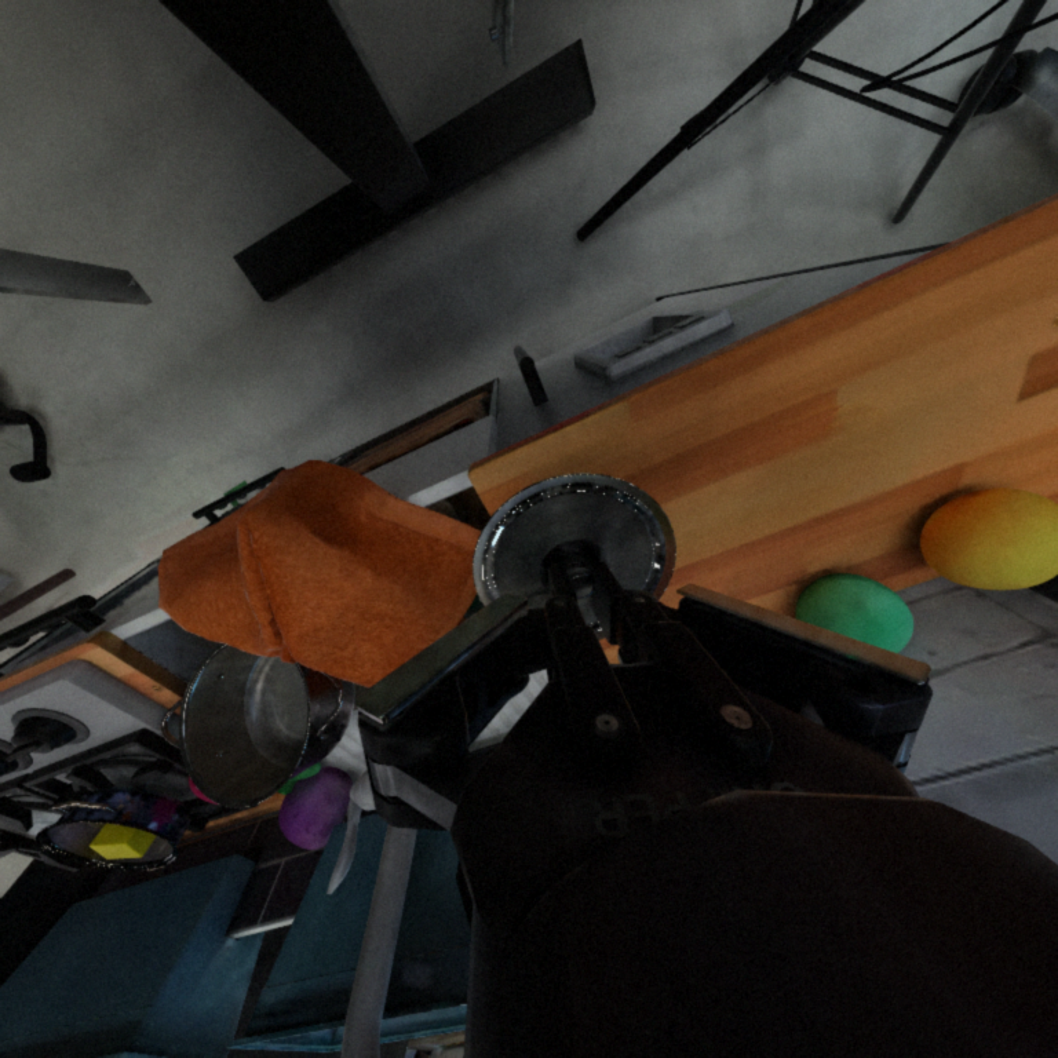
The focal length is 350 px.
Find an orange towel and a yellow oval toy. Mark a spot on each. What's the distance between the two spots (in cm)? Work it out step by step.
Orange towel: pixel (331, 612), depth ≈ 22.9 cm
Yellow oval toy: pixel (991, 521), depth ≈ 21.6 cm
Difference across the image ≈ 41.9 cm
Depth difference = 22.9 − 21.6 = 1.3 cm
Distance = √(difference across the image² + depth difference²) = √(41.9² + 1.3²) = 41.9 cm
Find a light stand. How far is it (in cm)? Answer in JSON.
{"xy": [792, 39], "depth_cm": 34.8}
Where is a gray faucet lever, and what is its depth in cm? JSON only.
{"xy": [362, 790], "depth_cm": 29.7}
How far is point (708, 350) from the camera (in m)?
0.264
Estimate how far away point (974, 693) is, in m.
0.228
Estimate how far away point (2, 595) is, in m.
0.906
